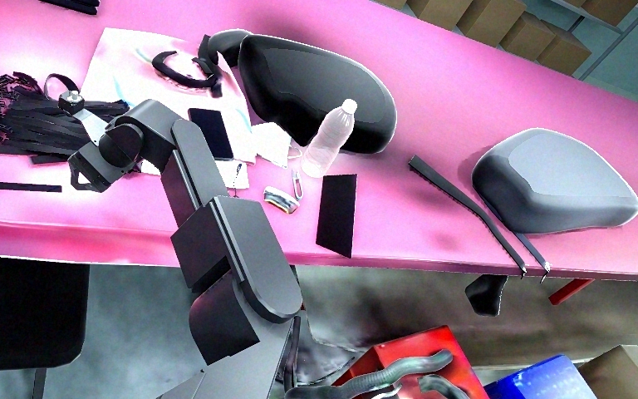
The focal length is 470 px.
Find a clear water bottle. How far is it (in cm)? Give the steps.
Location: (330, 132)
Edges: (316, 135), (338, 149)
Size in the image = √((338 - 316)² + (149 - 135)²) = 26 px
True size ≈ 6.1 cm
Distance = focal length · true size / size in the image = 470 · 6.1 / 26 = 110.3 cm
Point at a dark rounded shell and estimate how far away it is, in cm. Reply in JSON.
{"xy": [537, 192], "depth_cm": 137.3}
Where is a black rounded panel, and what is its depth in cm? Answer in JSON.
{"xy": [298, 82], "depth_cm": 126.9}
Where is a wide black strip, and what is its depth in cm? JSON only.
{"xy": [341, 217], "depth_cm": 109.3}
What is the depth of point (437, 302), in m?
1.833
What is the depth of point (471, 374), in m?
1.152
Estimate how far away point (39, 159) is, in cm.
83.3
